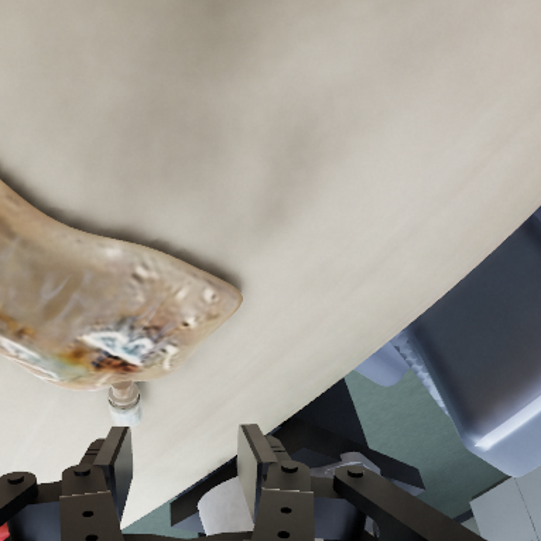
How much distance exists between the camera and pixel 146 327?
17.6cm

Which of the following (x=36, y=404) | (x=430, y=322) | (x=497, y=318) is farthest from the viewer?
(x=430, y=322)

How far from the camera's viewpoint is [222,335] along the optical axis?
21.4 cm

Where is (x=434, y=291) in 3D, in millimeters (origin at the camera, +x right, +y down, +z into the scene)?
(97, 8, 225)

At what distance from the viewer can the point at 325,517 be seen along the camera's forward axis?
95mm

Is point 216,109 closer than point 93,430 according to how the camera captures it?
Yes

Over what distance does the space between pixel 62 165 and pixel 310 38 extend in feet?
0.356

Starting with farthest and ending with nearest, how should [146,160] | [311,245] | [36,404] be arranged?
[36,404] → [311,245] → [146,160]

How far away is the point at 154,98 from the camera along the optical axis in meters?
0.140

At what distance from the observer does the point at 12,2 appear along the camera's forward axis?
0.104m

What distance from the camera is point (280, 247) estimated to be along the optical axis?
0.190 m

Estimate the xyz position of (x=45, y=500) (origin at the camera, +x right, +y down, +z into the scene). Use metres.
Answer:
(-0.058, 0.058, 0.079)

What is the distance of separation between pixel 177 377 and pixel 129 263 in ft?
0.300

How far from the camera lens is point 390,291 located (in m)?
0.219

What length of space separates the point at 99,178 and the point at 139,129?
0.087ft

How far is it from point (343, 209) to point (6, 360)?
0.657ft

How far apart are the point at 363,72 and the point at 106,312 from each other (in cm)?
15.1

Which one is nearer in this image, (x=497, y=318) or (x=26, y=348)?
(x=26, y=348)

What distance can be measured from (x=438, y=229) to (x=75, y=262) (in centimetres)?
17.6

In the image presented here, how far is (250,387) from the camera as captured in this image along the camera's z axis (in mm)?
243

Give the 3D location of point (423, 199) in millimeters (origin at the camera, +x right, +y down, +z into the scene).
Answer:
(75, -37, 189)

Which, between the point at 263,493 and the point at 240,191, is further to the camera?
the point at 240,191

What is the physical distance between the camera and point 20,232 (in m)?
0.141
